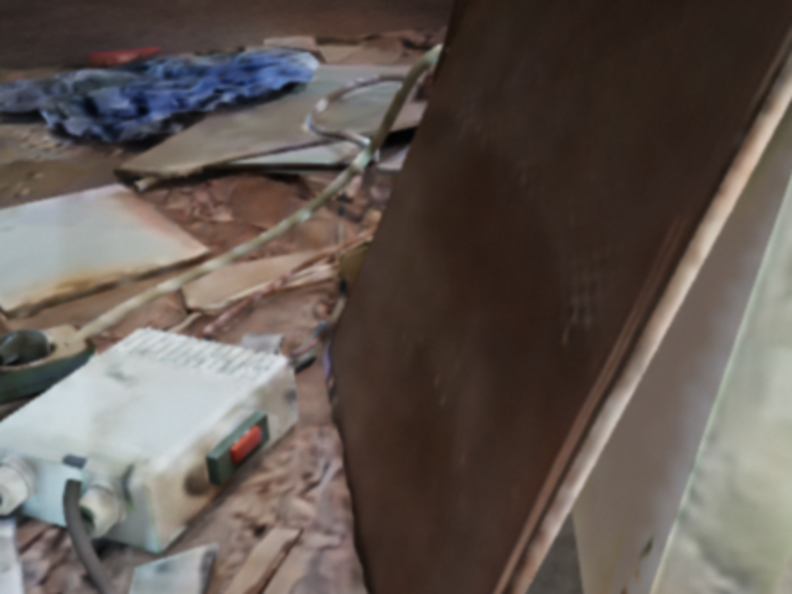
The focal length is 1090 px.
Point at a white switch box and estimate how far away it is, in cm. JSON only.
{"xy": [155, 436], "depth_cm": 65.8}
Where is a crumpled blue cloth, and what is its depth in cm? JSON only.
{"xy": [117, 108], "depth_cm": 130.2}
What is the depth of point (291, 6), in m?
1.941
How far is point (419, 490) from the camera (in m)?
0.575
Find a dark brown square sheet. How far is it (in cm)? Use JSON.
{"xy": [609, 130], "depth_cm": 48.4}
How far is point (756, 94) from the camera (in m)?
0.384
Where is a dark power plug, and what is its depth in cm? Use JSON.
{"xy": [15, 345], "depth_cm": 74.3}
